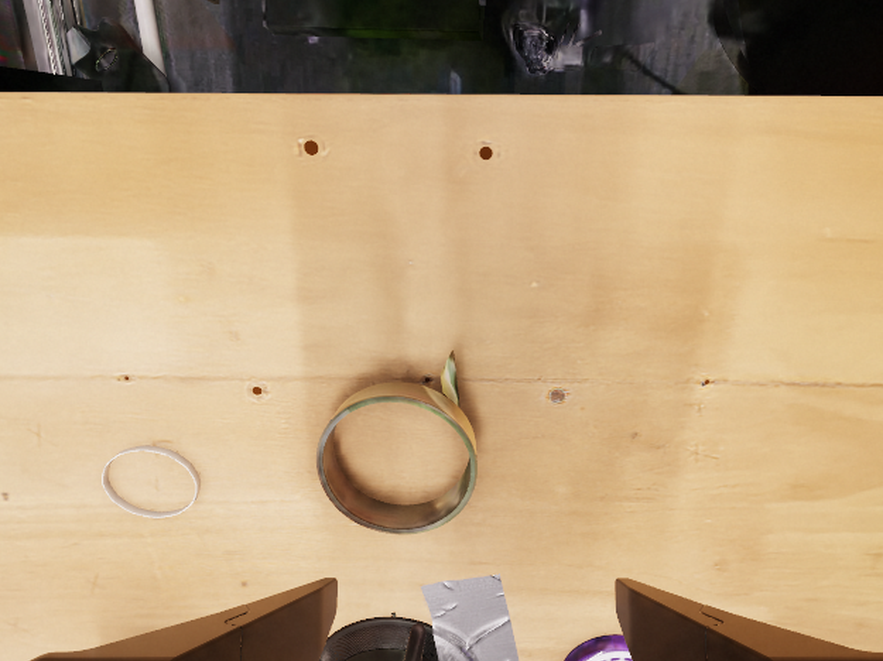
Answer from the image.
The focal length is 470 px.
In a straight line, how far is the tape roll near (396, 391) from the fingertips?
(A) 0.101 metres (B) 0.048 metres (C) 0.215 metres
A
How much reach is still needed along the approach axis to get level with point (287, 551)?
(A) 0.274 metres (B) 0.138 metres
B
how much do we shift the wrist sideways to center the fingers on point (287, 551)
(A) right: 0.114 metres (B) left: 0.114 metres
B
Lateral offset, tool tip to point (584, 225)?
(A) right: 0.051 metres (B) left: 0.051 metres
A
How much more forward travel do the fingers need to be level with point (584, 225)?
(A) 0.101 metres (B) 0.070 metres (C) 0.033 metres (D) 0.048 metres
B
